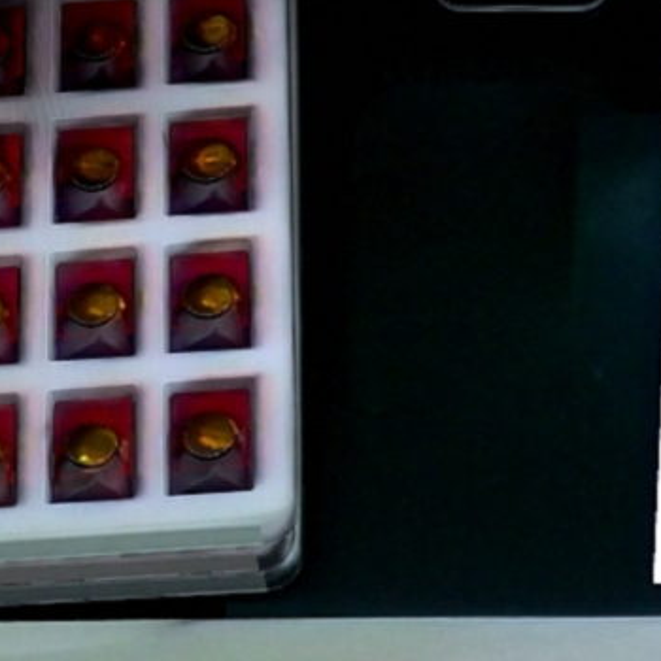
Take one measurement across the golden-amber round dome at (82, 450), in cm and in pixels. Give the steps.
Actual size ≈ 3.2 cm
Edge pixels: (54, 450), (132, 450)
Apparent size = 132 - 54 = 78 px
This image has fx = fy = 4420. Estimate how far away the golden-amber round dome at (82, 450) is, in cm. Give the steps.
Distance from the camera = focal length * actual size / apparent size = 4420 * 3.2 / 78 = 181.3 cm
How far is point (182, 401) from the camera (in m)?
1.852
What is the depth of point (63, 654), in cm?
183.6
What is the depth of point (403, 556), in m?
1.847
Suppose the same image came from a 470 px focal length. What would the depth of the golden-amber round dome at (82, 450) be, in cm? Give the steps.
Distance from the camera = focal length * actual size / apparent size = 470 * 3.2 / 78 = 19.3 cm
